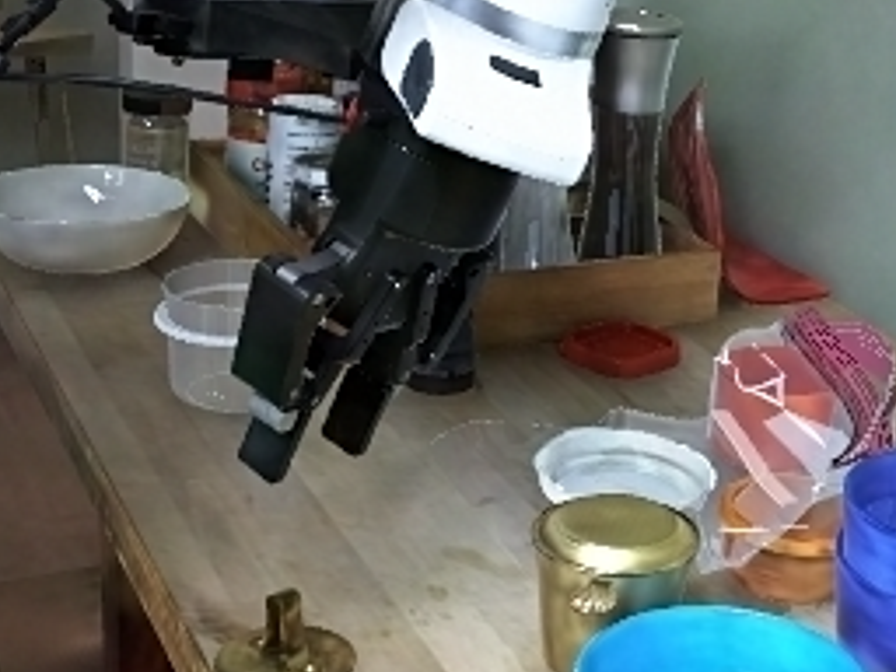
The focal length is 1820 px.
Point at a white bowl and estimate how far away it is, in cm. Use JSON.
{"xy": [110, 236], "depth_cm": 118.2}
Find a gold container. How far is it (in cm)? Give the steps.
Position in the image: (593, 554)
Endpoints: (539, 591), (685, 580)
Size in pixels = √((685 − 539)² + (591 − 580)²) = 146 px
Physical size ≈ 6.3 cm
Distance = focal length × physical size ÷ size in pixels = 1820 × 6.3 ÷ 146 = 78.5 cm
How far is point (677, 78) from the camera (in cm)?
147.7
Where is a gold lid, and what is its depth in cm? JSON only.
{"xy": [285, 656], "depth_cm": 78.2}
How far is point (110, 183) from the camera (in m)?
1.301
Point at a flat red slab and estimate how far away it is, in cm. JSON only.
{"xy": [792, 285], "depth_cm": 131.3}
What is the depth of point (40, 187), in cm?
128.3
